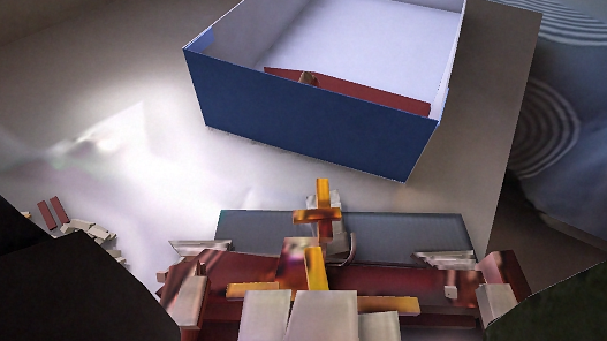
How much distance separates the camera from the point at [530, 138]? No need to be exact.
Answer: Maybe 63 cm.
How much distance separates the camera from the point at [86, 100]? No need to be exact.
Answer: Maybe 31 cm.
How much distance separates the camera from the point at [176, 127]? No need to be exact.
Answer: Maybe 29 cm.
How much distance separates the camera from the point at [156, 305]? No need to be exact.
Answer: Maybe 7 cm.
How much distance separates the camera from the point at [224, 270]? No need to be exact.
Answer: Maybe 17 cm.
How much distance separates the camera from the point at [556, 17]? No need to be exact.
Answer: Maybe 54 cm.
